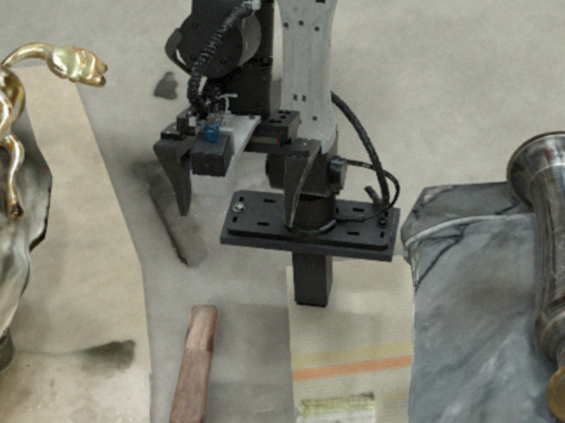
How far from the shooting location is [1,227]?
155.9cm

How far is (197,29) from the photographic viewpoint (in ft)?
3.72

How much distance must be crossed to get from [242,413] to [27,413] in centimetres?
25.8

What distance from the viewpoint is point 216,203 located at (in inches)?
75.14

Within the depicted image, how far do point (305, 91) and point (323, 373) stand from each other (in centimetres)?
37.7

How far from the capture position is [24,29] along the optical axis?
7.232 feet

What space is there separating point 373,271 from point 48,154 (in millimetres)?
515

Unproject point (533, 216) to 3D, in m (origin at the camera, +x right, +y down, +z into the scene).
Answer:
(0.276, 0.006, 1.511)

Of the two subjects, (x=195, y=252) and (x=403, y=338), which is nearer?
(x=403, y=338)

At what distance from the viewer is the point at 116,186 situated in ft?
6.37

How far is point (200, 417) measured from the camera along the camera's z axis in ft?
5.29

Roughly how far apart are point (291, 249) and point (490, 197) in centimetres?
25.9

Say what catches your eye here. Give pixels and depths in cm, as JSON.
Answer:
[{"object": "reddish-brown wooden stick", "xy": [202, 316], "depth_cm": 172.2}]

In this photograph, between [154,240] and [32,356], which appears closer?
[32,356]

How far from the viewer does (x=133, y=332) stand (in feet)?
5.72

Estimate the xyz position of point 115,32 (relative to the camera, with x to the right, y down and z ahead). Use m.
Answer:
(-0.264, -0.284, 2.190)

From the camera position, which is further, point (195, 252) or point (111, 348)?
point (195, 252)

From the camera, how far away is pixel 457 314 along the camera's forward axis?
1.41m
